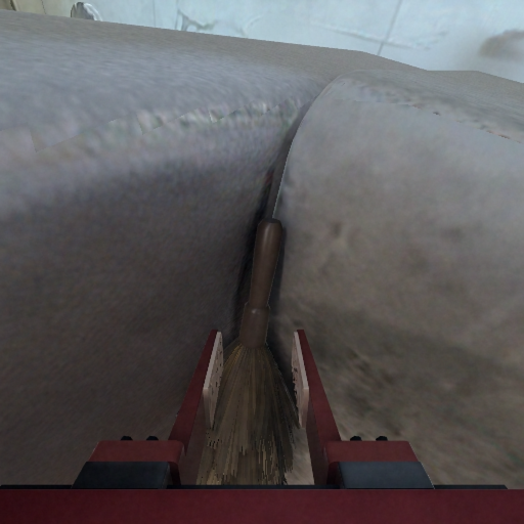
The TCP reaches the spot at pixel (302, 282) after a tool-frame translation of 3cm right, 3cm up and 2cm forward.
To face the spot at pixel (344, 377) head-on, the hand should translate 5cm right and 3cm down.
The along-axis distance from the fingertips to the spot at pixel (335, 237) works out to 1cm.
To line the gripper up with the spot at pixel (335, 237), it should move 4cm right and 6cm up.
In this image, the depth of the spot at pixel (344, 377) is roughly 18cm.
